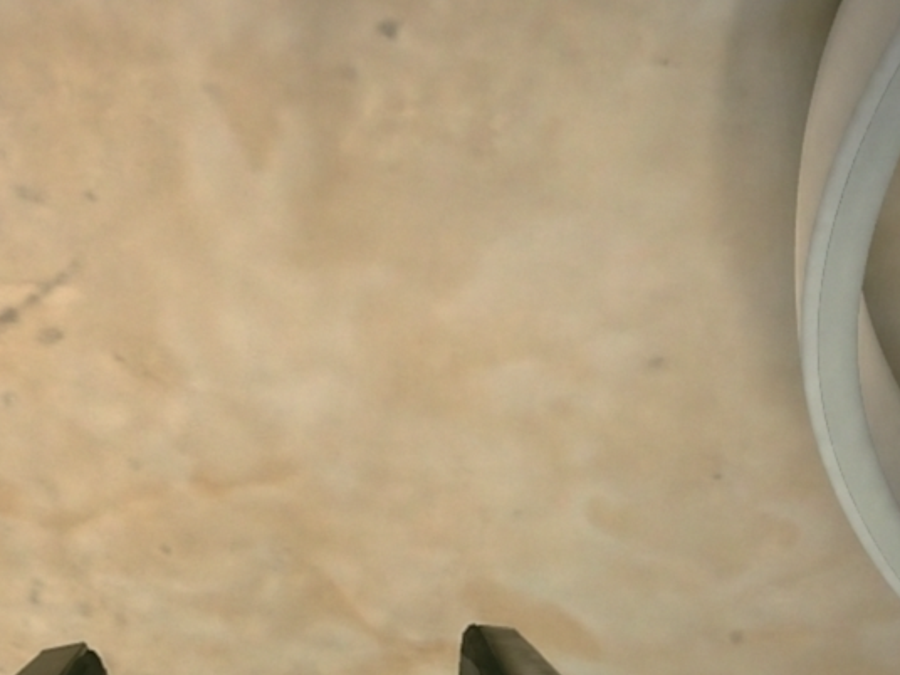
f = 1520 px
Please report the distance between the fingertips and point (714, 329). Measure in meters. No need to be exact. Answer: The fingertips are 0.13 meters from point (714, 329).
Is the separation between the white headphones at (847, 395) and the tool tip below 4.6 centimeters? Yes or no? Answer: No
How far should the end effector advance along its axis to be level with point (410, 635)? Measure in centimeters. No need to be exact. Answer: 8 centimeters forward.
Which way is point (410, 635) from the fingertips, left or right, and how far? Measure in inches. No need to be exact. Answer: About 1 inch to the right.
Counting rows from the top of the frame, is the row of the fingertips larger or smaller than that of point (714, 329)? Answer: The row number is larger for the fingertips.
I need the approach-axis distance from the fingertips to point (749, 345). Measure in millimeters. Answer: Around 89 millimeters to go.
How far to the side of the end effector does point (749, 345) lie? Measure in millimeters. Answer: Roughly 75 millimeters to the right for point (749, 345).
